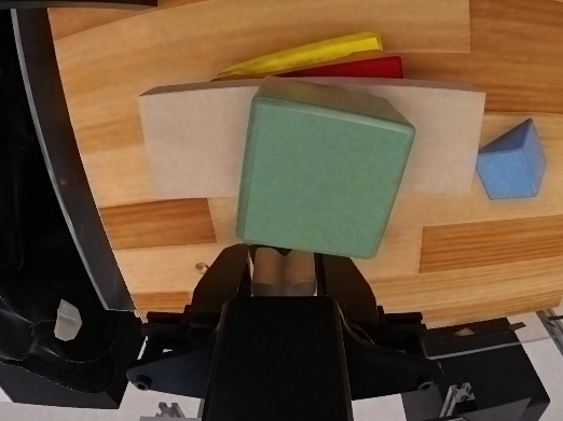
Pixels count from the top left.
### Any idea how wide the green block seen at [338, 206] is? A rough figure will do.
3 centimetres

### Say which is more distant from the camera: the green block seen at [338, 206] or the blue triangular block seen at [523, 164].
the blue triangular block

